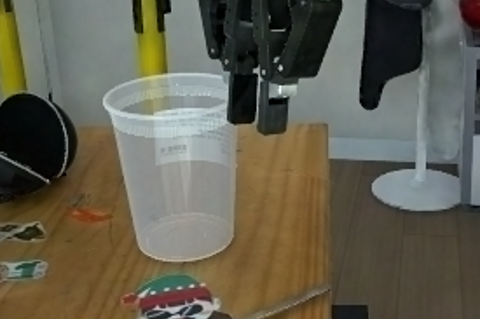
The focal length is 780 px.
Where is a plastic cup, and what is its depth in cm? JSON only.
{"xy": [182, 196], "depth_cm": 63.6}
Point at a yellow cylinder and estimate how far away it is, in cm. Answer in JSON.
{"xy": [9, 61], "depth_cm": 202.4}
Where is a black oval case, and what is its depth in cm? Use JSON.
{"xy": [28, 131], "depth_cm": 91.3}
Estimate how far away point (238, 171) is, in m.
0.839
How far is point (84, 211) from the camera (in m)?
0.763
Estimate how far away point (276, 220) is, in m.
0.730
